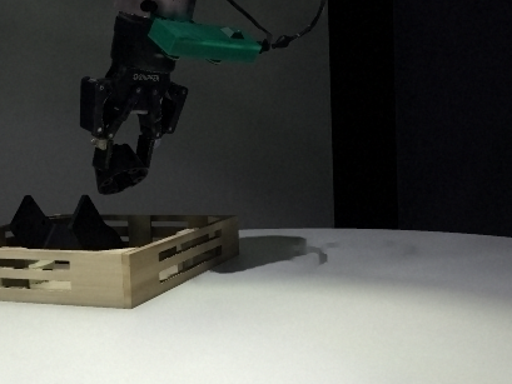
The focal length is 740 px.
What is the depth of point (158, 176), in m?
1.51
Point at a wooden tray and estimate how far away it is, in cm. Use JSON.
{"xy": [183, 255], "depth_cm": 78.8}
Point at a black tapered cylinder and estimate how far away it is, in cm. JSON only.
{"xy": [110, 181], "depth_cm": 84.3}
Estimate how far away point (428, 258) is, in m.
0.87
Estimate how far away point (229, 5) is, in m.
1.54
